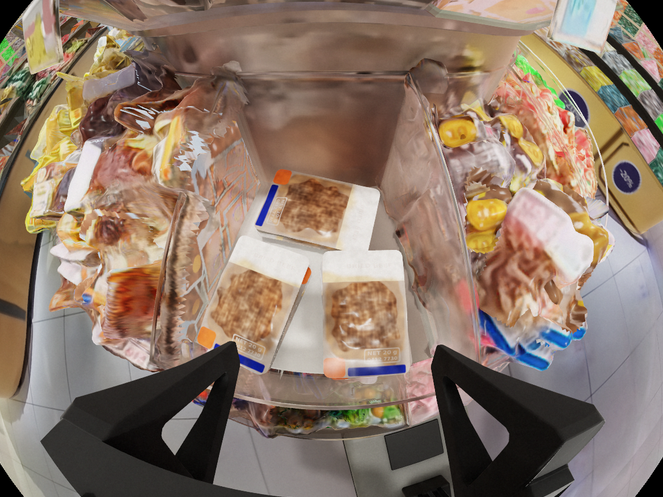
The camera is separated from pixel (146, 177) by 160 mm.
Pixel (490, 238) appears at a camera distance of 196 mm.
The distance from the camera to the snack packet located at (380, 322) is 238 mm.
